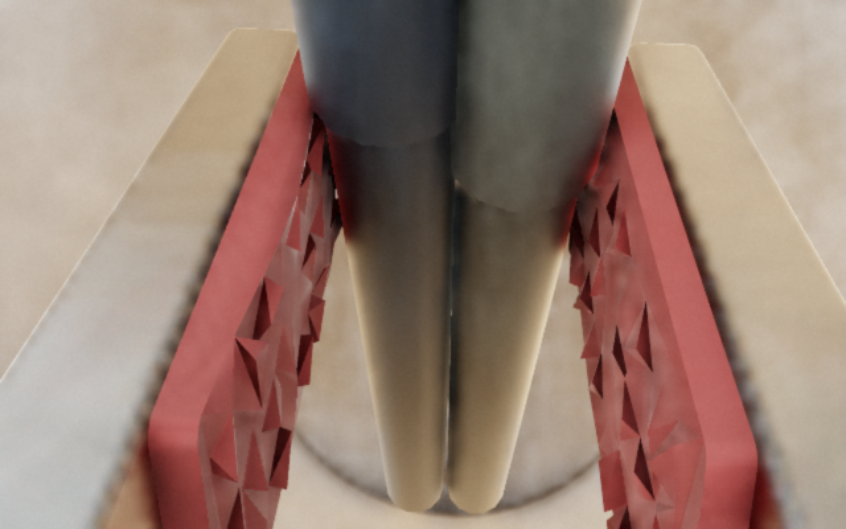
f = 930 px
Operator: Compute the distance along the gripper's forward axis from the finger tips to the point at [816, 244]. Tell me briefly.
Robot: 0.8 cm in the pointing direction.
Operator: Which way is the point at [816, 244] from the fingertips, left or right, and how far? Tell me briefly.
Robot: Close to 3.3 cm right.
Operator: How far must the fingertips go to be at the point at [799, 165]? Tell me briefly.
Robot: The gap is 3.2 cm.
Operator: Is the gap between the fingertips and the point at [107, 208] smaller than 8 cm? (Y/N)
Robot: Y
